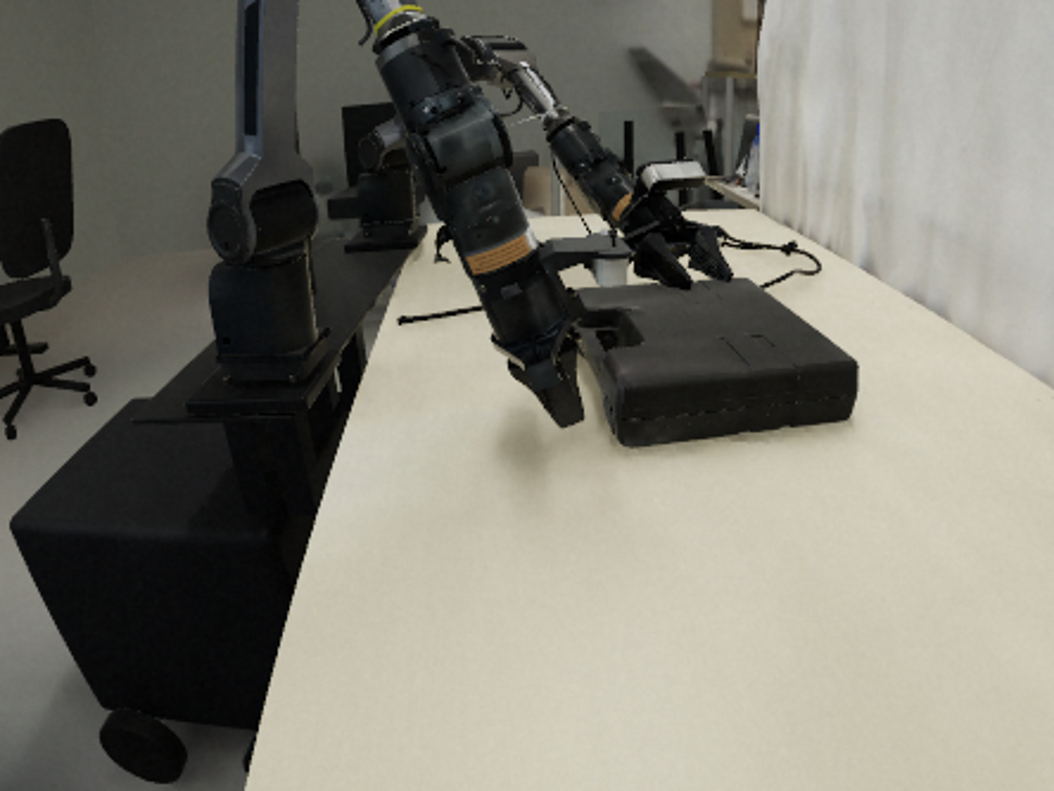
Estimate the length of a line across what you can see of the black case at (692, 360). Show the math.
Physical span ~ 22.2 cm
Endpoints: (591, 369), (844, 349)
Span in the image = sqrt((844 - 591)**2 + (369 - 349)**2) = 254 px
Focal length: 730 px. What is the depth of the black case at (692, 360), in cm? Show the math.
Depth = focal length * physical span / span in the image = 730 * 22.2 / 254 = 63.8 cm
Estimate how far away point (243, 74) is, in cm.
52.8
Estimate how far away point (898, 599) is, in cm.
39.4
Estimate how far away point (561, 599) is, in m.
0.410
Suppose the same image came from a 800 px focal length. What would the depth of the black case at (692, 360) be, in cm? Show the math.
Depth = focal length * physical span / span in the image = 800 * 22.2 / 254 = 69.9 cm
